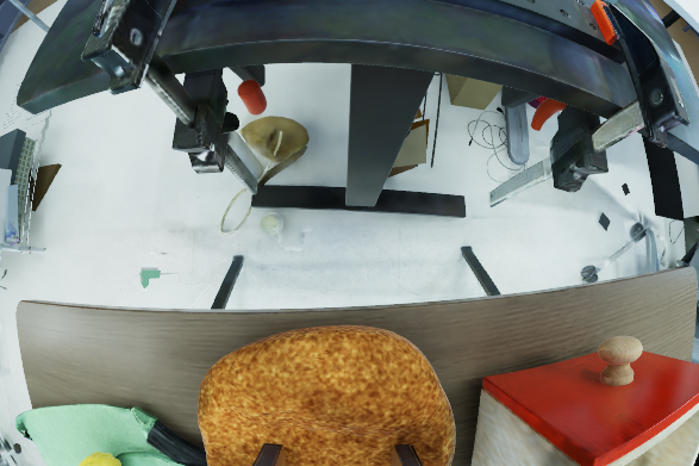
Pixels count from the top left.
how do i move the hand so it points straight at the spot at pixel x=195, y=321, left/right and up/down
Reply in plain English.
77 millimeters left and 48 millimeters up to line up with the spot at pixel x=195, y=321.
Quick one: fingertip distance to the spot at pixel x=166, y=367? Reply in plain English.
The gap is 114 millimeters.
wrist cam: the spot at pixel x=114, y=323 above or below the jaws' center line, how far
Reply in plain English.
Should be 41 millimeters up.
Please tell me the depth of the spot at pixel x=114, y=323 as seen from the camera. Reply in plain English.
Around 150 millimeters.
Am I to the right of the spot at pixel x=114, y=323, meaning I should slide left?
yes
